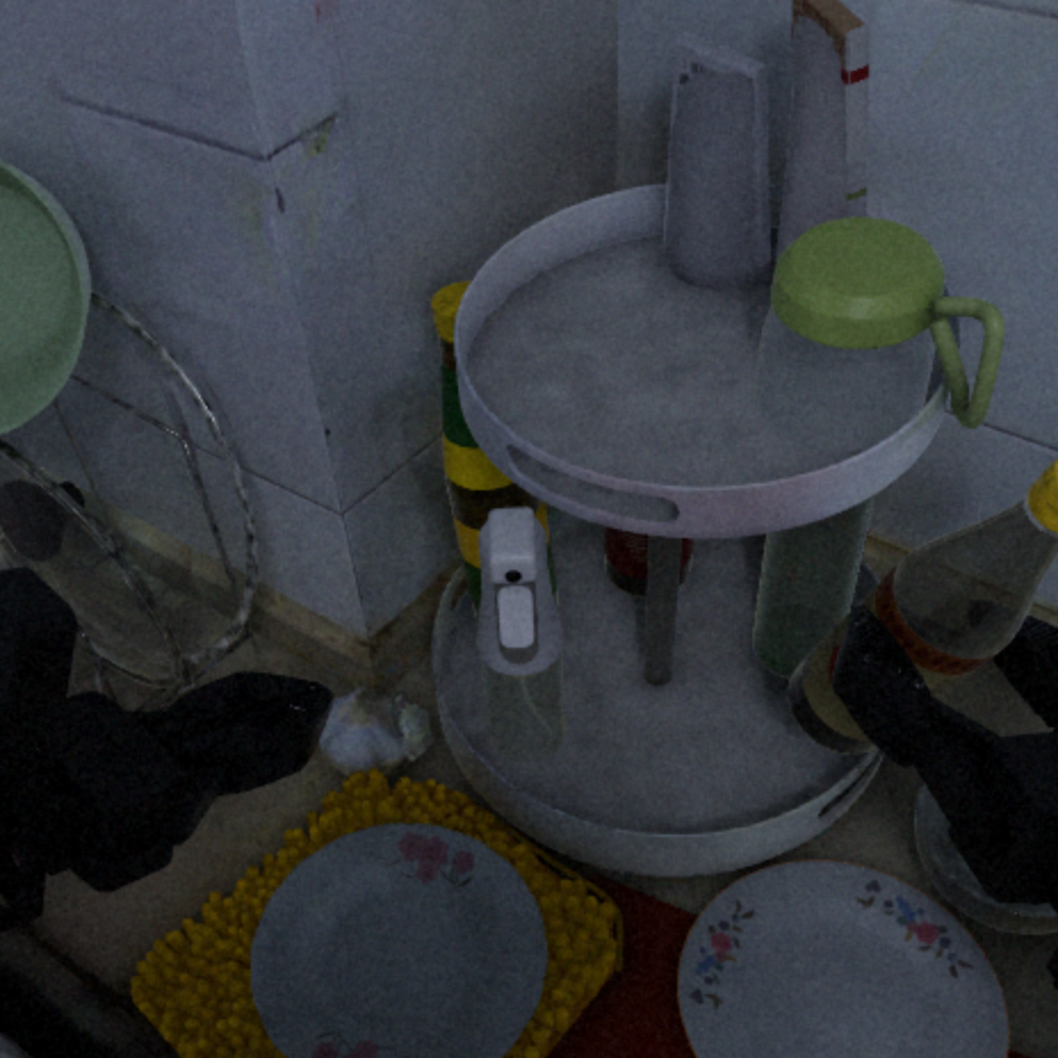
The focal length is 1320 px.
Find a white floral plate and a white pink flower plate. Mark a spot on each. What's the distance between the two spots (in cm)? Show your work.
White floral plate: at (780, 986), depth ≈ 73.9 cm
White pink flower plate: at (345, 940), depth ≈ 78.5 cm
Gap across the image ≈ 24.6 cm
Depth gap = 78.5 - 73.9 = 4.6 cm
Total distance = √(gap across the image² + depth gap²) = √(24.6² + 4.6²) = 25.0 cm
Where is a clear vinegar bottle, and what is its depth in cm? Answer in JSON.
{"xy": [947, 641], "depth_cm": 61.7}
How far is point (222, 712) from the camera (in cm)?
67.7
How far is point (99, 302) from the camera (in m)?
0.78
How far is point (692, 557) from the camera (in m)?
0.94
